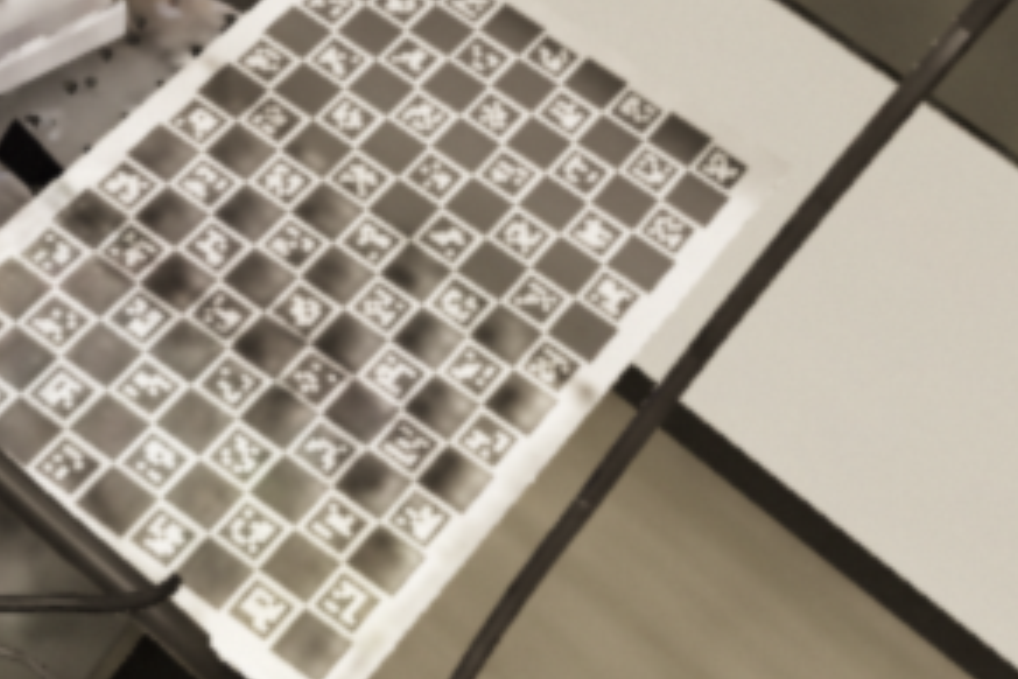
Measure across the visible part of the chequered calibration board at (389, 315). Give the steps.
Actual size ≈ 20.1 cm
Edge pixels: (140, 107), (555, 453)
Size in the image = √((555 - 140)² + (453 - 107)²) = 540 px
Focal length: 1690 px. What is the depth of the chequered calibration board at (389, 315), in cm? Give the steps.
Depth = focal length · actual size / size in the image = 1690 · 20.1 / 540 = 62.9 cm
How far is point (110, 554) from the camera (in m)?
0.517
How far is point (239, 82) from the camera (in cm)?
63.1
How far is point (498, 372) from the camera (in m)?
0.591
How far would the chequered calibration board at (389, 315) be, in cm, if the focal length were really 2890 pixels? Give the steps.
Depth = focal length · actual size / size in the image = 2890 · 20.1 / 540 = 107.6 cm
